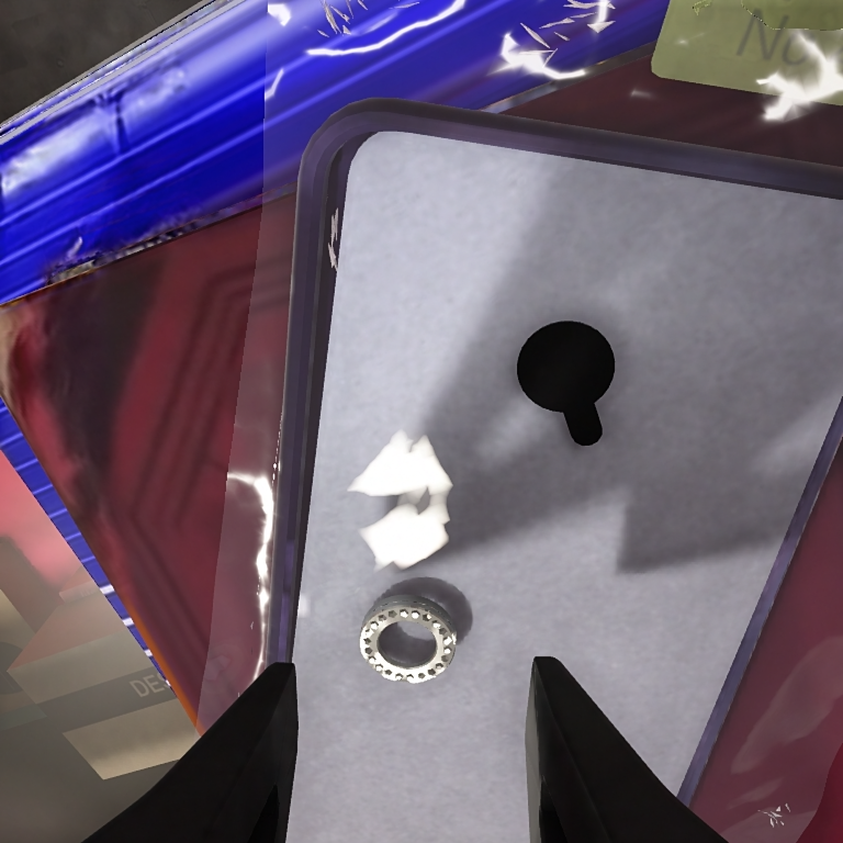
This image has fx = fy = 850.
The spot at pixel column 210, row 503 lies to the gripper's left.
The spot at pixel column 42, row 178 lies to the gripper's left.
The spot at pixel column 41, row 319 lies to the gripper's left.
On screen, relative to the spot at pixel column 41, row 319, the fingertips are lower.
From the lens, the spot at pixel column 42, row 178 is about 15 cm away.
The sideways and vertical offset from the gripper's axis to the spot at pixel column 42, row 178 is 7 cm to the left and 5 cm up.
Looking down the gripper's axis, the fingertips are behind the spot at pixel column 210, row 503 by 3 cm.
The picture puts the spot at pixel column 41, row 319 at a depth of 13 cm.
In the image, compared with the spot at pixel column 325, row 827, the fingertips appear higher.
